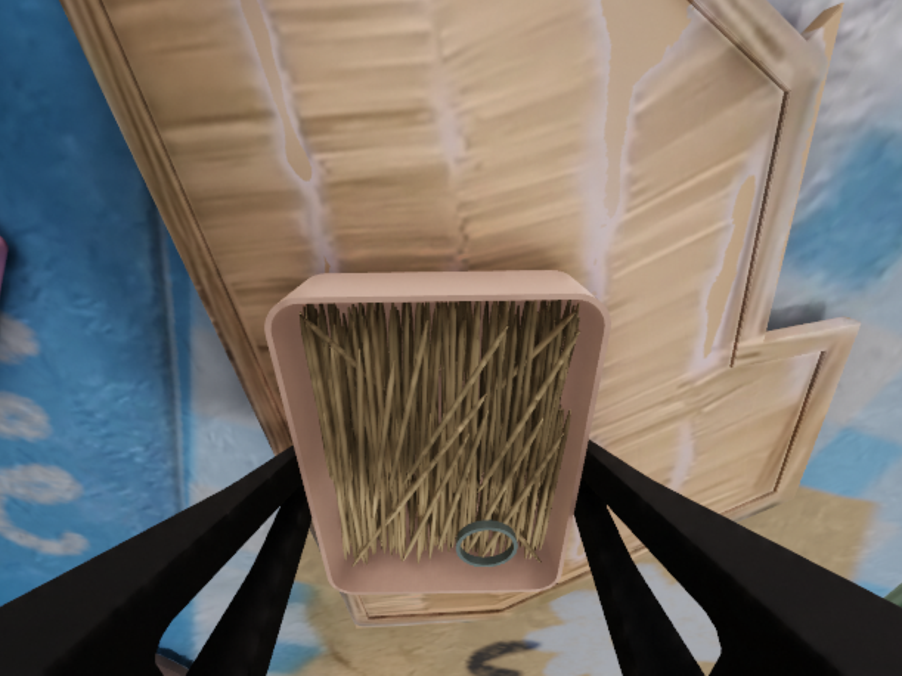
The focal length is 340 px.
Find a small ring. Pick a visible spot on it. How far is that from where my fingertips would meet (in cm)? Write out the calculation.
Where the fingertips would meet: pixel (442, 448), depth ≈ 11.2 cm
Small ring: pixel (487, 560), depth ≈ 11.8 cm
Forward = object depth - fingertip depth = 11.8 - 11.2 = 0.6 cm
Right of the fingertips ≈ 1.6 cm
Down from the fingertips ≈ 4.2 cm
Distance = sqrt(forward^2 + right^2 + down^2) = sqrt(0.6^2 + 1.6^2 + 4.2^2) = 4.5 cm
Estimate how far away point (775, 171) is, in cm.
8.3
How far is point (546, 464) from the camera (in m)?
0.10
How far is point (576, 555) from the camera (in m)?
0.15
